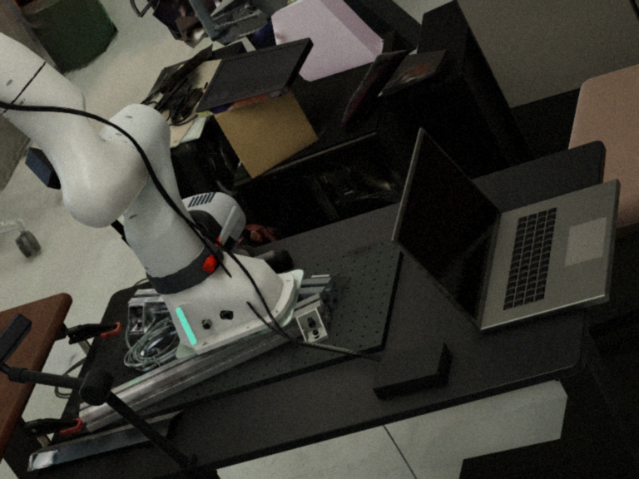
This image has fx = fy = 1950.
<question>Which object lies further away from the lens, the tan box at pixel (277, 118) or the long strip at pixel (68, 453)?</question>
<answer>tan box</answer>
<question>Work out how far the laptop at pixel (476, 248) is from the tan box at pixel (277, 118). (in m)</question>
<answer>1.31</answer>
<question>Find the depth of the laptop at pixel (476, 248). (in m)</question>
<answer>3.12</answer>
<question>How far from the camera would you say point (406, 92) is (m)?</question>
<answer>4.61</answer>
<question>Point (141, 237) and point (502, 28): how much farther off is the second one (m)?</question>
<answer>1.19</answer>
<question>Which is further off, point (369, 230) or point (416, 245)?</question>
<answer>point (369, 230)</answer>
